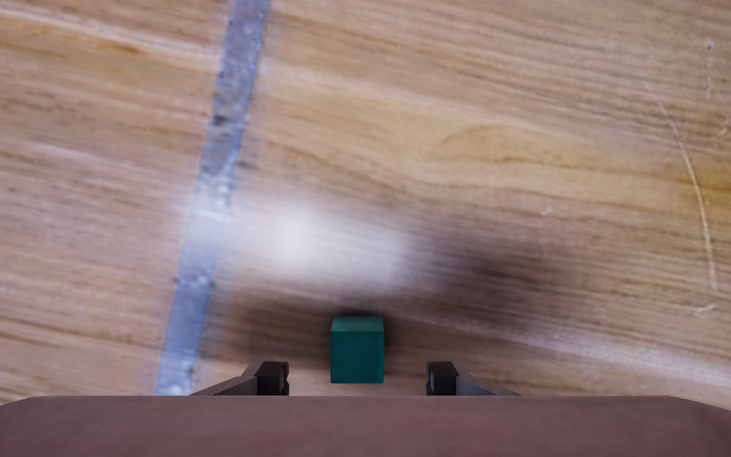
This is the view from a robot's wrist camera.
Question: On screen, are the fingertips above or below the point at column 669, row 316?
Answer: Below.

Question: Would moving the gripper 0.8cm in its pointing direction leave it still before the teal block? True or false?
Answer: True.

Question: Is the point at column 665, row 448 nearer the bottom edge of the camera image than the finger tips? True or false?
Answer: True.

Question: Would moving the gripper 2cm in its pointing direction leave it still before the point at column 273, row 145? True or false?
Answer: True.

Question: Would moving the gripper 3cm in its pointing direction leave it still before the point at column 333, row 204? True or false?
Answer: True.

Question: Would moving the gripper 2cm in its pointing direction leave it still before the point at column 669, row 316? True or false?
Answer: True.

